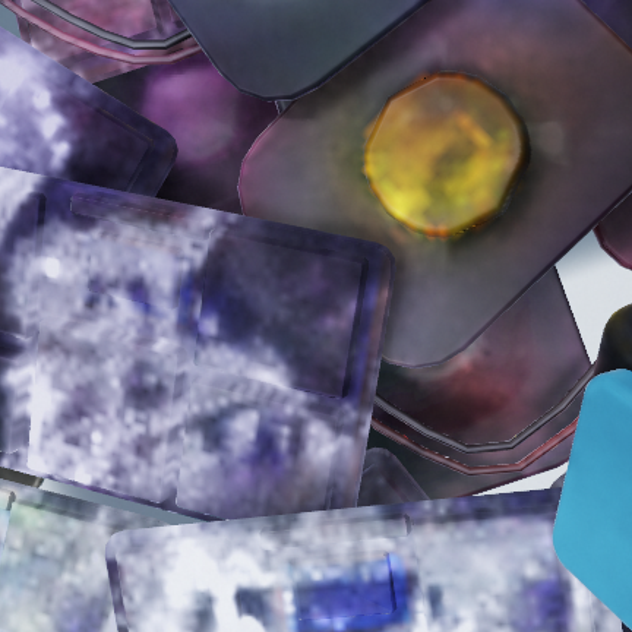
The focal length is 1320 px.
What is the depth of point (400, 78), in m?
0.163
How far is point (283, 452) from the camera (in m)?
0.171
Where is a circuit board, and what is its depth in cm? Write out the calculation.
Location: (95, 315)
Edges: (112, 497), (172, 200)
Size in pixels = sqrt((172 - 112)^2 + (497 - 200)^2) = 303 px
Real size ≈ 4.2 cm
Distance = focal length * real size / size in pixels = 1320 * 4.2 / 303 = 18.3 cm
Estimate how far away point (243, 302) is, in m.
0.168
